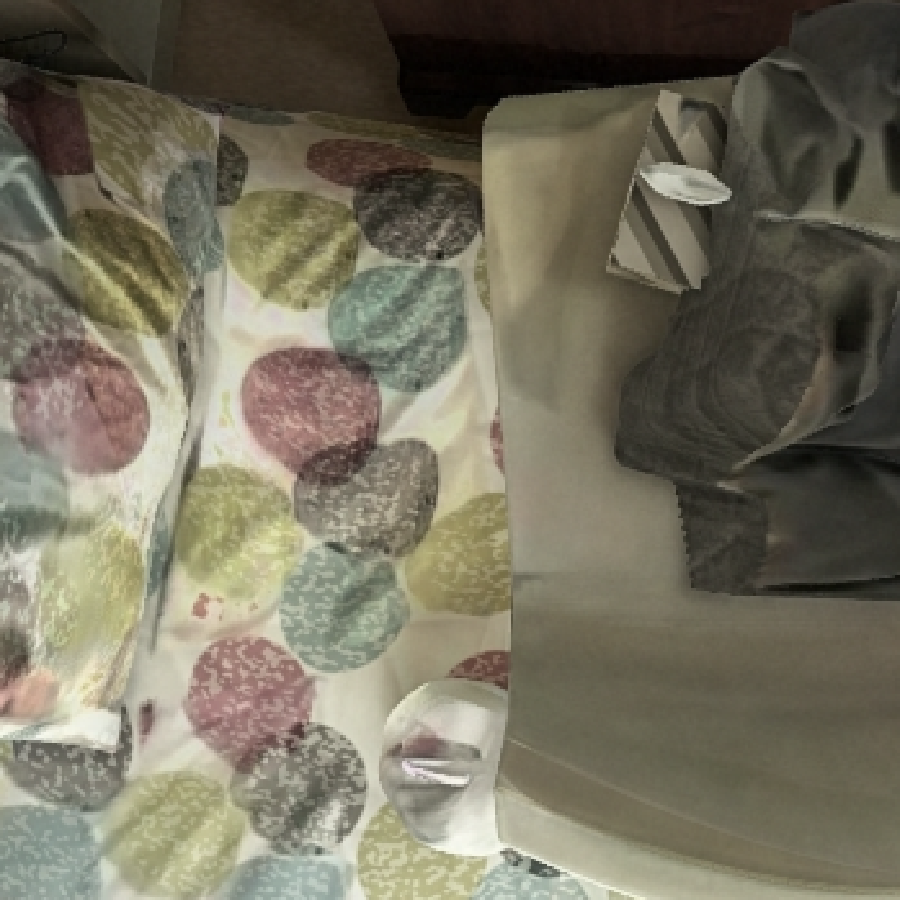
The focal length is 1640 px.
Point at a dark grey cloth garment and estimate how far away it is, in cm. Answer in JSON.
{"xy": [865, 465], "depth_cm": 107.6}
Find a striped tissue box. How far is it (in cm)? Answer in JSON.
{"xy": [679, 194], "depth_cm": 97.3}
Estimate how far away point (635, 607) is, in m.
1.15
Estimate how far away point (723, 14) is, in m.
1.58
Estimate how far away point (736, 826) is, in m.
0.86
